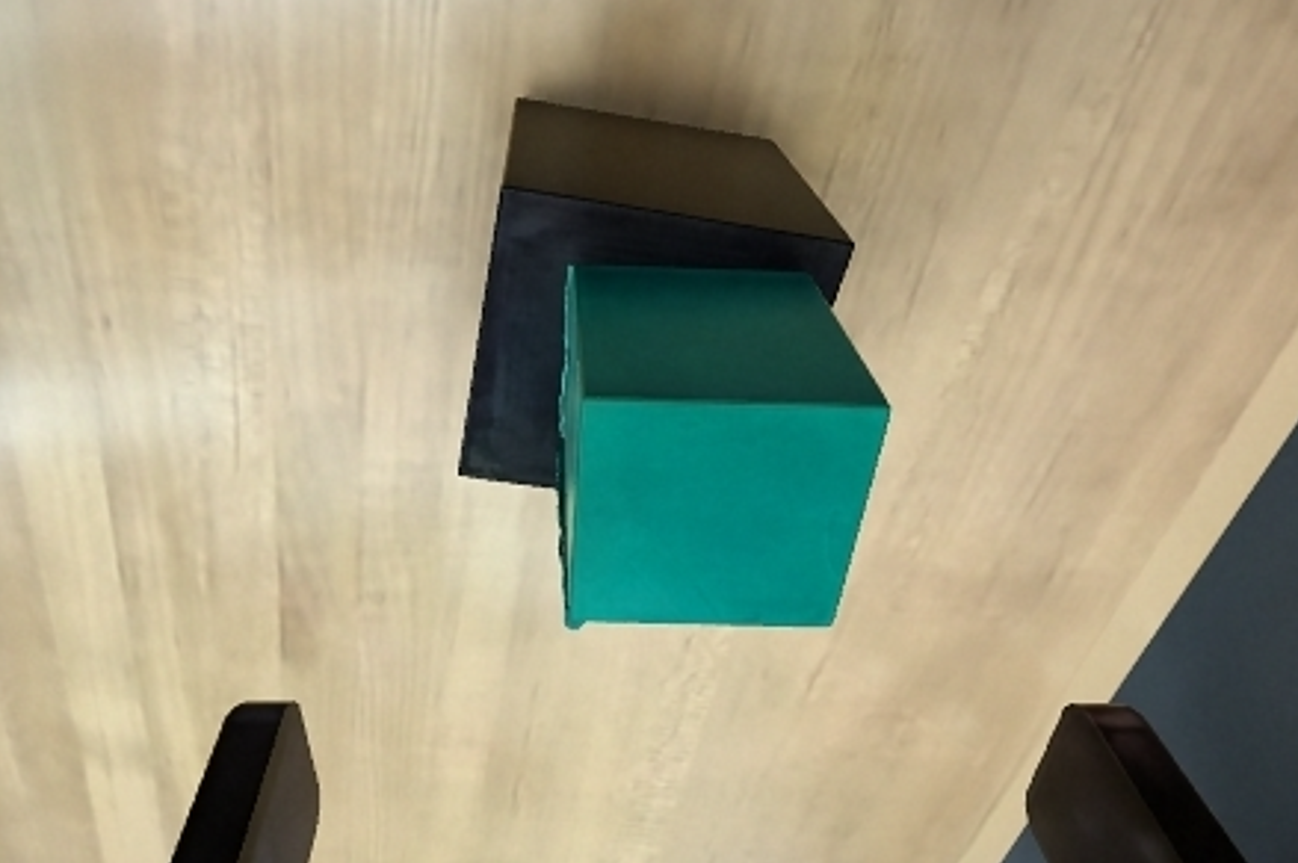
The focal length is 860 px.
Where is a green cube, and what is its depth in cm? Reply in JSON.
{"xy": [678, 427], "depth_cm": 12.1}
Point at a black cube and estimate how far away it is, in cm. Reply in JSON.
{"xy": [643, 217], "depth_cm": 15.4}
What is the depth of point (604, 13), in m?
0.20
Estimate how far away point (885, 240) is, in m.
0.23
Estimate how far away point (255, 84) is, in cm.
20.9
